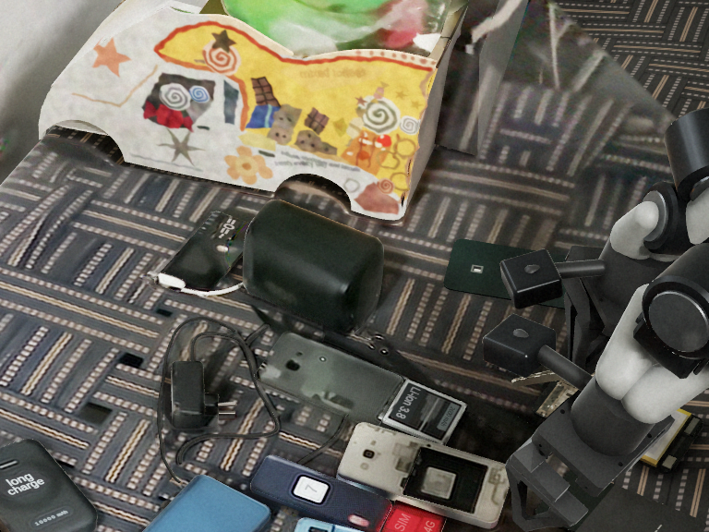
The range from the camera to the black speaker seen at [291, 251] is 1.70 metres.
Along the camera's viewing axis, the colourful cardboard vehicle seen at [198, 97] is 1.83 metres out.
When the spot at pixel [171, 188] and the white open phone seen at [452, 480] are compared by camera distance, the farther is the spot at pixel [171, 188].
